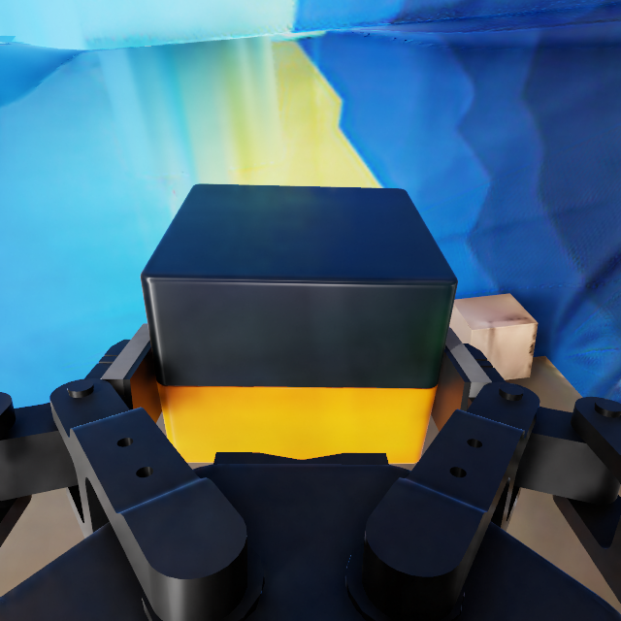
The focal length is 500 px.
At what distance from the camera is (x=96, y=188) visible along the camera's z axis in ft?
1.116

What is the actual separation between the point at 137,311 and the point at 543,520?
12.24 inches

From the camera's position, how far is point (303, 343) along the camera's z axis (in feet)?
0.411

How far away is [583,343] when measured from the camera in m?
0.428

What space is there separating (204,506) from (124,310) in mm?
347

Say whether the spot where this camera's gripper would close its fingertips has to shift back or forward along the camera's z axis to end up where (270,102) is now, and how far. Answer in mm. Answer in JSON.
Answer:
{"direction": "forward", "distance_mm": 166}

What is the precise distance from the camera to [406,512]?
6.4 cm

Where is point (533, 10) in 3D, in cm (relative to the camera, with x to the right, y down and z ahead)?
(10.9, -14.7, 24.4)

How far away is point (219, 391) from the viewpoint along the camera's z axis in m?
0.133

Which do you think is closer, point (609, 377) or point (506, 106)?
point (506, 106)

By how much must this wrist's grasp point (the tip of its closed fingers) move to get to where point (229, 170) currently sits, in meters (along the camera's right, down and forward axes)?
(-0.052, -0.108, 0.185)

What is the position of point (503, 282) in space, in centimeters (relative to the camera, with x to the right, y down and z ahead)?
(15.3, -2.2, 39.5)

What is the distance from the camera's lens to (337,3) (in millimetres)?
233

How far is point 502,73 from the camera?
0.322m

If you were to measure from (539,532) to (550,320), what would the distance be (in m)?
0.192

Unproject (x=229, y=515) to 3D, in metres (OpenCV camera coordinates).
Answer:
(-0.010, 0.026, 0.063)

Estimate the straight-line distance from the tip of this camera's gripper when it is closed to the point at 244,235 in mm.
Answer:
40

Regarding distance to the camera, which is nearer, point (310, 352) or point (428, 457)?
point (428, 457)

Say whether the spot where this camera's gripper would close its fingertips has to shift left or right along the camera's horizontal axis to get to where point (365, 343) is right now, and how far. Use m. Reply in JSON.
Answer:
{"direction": "right", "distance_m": 0.018}

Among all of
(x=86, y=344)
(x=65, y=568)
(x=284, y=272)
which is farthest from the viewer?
(x=86, y=344)

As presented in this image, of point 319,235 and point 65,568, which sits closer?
point 65,568

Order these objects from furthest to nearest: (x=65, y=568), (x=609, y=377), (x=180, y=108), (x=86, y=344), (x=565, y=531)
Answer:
(x=609, y=377) → (x=86, y=344) → (x=180, y=108) → (x=565, y=531) → (x=65, y=568)

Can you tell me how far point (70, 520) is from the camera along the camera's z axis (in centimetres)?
30.3

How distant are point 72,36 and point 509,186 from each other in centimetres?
28.8

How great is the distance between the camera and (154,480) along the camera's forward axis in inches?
2.84

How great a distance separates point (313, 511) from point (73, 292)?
352mm

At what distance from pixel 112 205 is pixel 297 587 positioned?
1.091 ft
